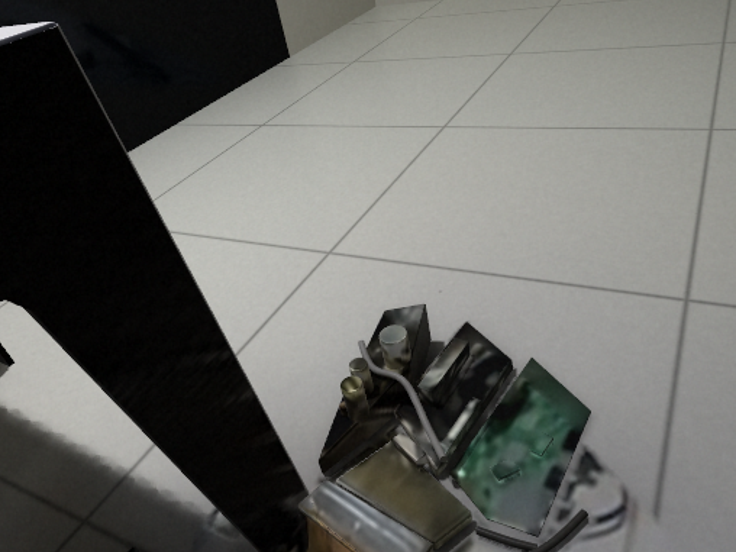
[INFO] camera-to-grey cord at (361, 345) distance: 52.1 centimetres
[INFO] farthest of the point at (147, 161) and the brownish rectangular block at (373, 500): the point at (147, 161)
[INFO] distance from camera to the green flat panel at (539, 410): 48.2 centimetres
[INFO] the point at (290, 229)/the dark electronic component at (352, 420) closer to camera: the dark electronic component at (352, 420)
